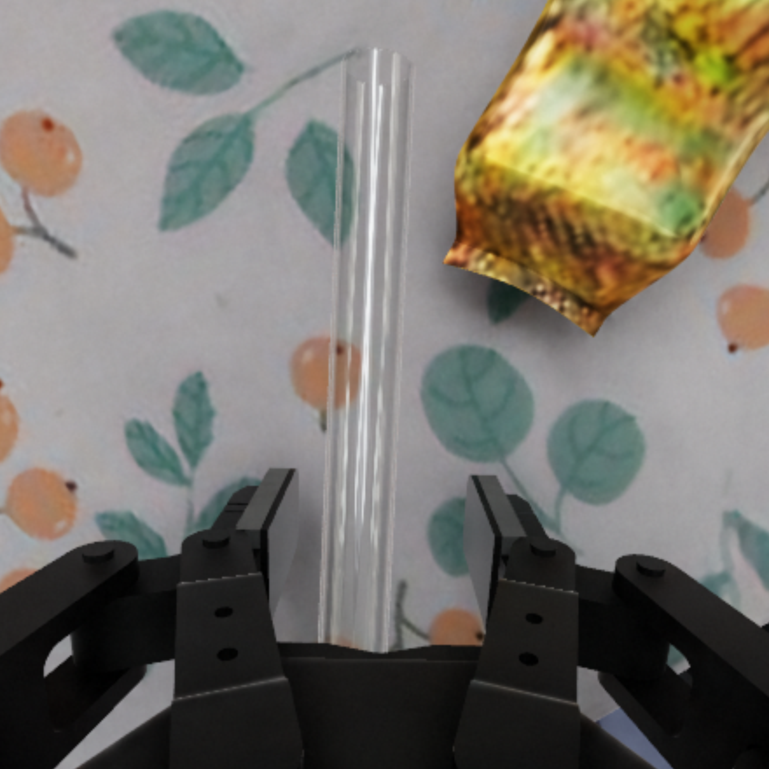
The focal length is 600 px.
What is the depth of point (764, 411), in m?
0.18
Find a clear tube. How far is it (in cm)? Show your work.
Location: (385, 179)
Opposite edges: (330, 348), (401, 351)
Size in the image = sqrt((401 - 330)**2 + (351 - 348)**2) = 71 px
True size ~ 1.9 cm
Depth = focal length * true size / size in the image = 600 * 1.9 / 71 = 16.1 cm
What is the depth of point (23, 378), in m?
0.17
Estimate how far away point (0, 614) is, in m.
0.09
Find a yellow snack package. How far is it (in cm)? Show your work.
Location: (649, 56)
Opposite edges: (540, 15), (762, 139)
Size in the image = sqrt((762 - 540)**2 + (139 - 15)**2) = 254 px
True size ~ 5.4 cm
Depth = focal length * true size / size in the image = 600 * 5.4 / 254 = 12.8 cm
